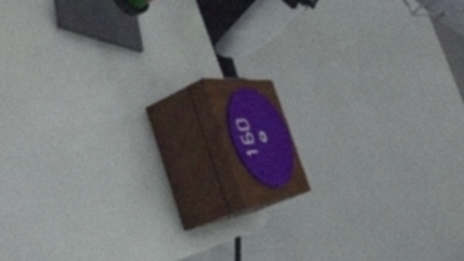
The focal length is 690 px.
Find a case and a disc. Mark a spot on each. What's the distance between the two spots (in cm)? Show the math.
Case: at (216, 180), depth ≈ 85.6 cm
Disc: at (260, 120), depth ≈ 93.0 cm
Offset across the image ≈ 9.1 cm
Depth offset = 93.0 - 85.6 = 7.4 cm
Total distance = sqrt(offset across the image^2 + depth offset^2) = sqrt(9.1^2 + 7.4^2) = 11.7 cm
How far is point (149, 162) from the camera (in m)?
0.89
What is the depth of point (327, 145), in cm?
294.2
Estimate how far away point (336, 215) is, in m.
2.77
